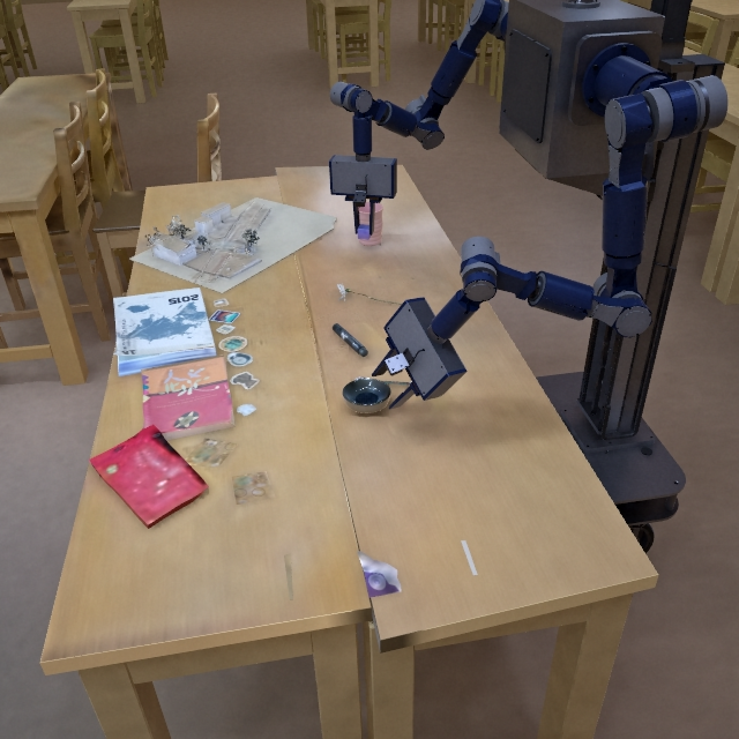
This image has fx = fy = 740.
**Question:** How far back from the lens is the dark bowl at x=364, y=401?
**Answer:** 142 centimeters.

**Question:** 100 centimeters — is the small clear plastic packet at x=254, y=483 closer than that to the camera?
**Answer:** Nope.

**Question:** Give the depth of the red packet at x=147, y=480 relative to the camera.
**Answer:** 126 centimeters.

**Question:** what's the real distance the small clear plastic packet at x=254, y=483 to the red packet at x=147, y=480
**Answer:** 18 centimeters.

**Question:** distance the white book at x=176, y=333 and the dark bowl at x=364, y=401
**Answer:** 48 centimeters.

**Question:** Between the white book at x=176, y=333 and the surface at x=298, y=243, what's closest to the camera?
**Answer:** The white book at x=176, y=333.

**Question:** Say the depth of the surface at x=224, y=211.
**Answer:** 217 centimeters.

